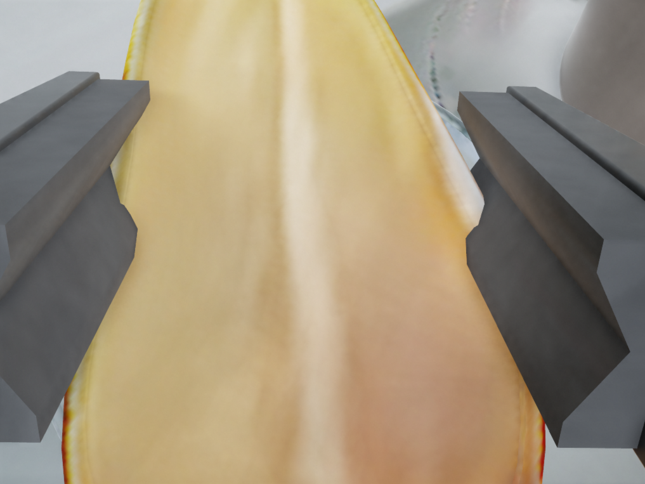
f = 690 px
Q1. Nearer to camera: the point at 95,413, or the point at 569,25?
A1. point at 95,413

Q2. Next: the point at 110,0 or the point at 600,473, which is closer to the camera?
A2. point at 600,473

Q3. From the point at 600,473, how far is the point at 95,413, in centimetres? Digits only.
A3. 20.6

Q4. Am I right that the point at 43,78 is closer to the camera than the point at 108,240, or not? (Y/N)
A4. N

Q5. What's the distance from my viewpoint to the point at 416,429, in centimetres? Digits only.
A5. 8.9

